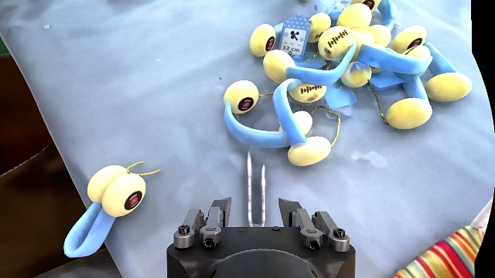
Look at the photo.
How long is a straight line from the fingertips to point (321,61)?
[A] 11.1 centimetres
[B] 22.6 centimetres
B

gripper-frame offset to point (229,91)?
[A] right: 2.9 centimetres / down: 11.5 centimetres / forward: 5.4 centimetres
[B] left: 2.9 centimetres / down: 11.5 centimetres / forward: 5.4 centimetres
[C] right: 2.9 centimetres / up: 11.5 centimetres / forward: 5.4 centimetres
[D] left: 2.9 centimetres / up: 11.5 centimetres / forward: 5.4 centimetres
D

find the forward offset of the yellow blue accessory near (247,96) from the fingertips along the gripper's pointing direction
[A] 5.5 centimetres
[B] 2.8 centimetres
A

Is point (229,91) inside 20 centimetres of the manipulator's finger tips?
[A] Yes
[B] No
A

